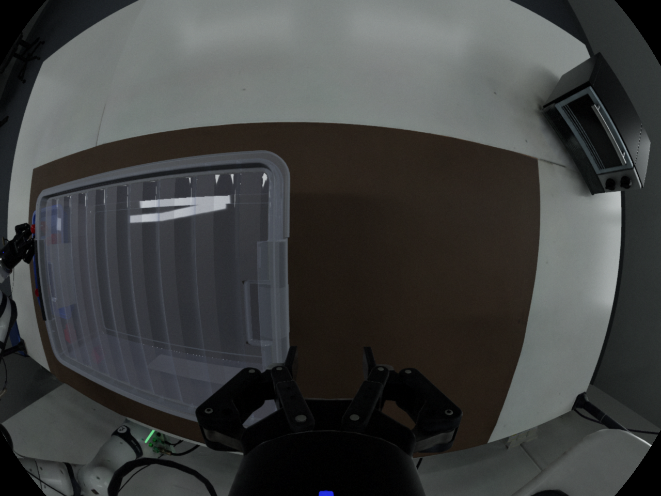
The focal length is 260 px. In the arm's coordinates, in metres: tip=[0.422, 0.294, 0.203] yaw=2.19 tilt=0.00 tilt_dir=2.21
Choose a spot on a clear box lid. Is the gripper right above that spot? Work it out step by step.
Clear box lid: pixel (189, 337)
Where the gripper would land: (330, 286)
Offset right in the picture ≈ -0.197 m
Offset up in the picture ≈ -0.042 m
Picture right, in the arm's axes = (cos(yaw), sin(yaw)) = (cos(2.19), sin(2.19)) = (-0.580, 0.814)
Picture up, in the arm's axes = (-sin(yaw), cos(yaw)) = (-0.814, -0.580)
Move = offset right × picture right + offset up × picture up = -0.197 × (-0.580, 0.814) + (-0.042) × (-0.814, -0.580) = (0.148, -0.136) m
Goal = tip + move = (0.422, 0.294) + (0.148, -0.136) = (0.570, 0.158) m
Length of the move = √(0.148² + (-0.136)²) = 0.201 m
Lined up (within 0.02 m)? 0.201 ≥ 0.02, so no
